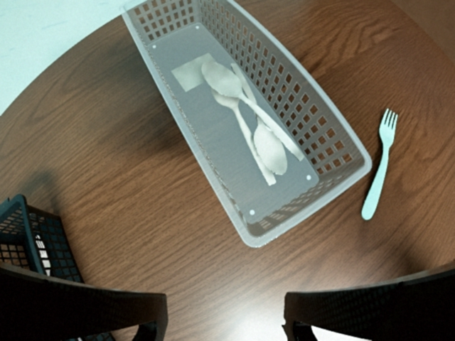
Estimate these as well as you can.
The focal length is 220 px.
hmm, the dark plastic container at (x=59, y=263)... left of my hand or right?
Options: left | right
left
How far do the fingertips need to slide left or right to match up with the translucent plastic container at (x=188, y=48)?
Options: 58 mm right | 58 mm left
58 mm left
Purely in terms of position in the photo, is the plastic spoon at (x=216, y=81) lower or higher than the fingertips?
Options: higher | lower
higher
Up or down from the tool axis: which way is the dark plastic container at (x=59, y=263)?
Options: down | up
down
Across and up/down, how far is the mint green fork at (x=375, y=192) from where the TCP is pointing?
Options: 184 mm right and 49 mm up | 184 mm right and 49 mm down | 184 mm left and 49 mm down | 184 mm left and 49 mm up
184 mm right and 49 mm up
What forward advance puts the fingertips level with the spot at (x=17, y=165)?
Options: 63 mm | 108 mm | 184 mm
184 mm
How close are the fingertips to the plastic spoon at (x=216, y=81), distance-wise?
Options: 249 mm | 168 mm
249 mm
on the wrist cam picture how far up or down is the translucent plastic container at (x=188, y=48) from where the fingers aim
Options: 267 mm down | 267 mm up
267 mm up
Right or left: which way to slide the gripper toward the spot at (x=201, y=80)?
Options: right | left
left
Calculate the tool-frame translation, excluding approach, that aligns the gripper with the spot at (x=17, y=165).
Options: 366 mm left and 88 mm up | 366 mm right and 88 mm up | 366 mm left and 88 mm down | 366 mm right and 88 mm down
366 mm left and 88 mm up
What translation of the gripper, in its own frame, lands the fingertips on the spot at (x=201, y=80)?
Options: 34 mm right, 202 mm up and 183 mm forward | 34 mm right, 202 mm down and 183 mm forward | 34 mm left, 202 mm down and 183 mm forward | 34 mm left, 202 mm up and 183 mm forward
34 mm left, 202 mm up and 183 mm forward
